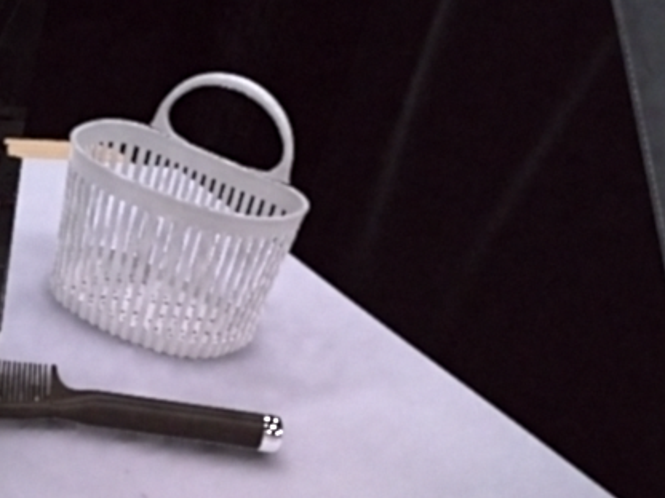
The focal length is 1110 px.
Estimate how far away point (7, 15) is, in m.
1.563
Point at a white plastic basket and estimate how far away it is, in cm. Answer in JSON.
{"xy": [71, 273], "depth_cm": 62.8}
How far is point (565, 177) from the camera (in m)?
1.415
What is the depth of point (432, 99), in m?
1.669
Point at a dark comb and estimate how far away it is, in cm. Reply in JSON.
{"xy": [88, 401], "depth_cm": 52.5}
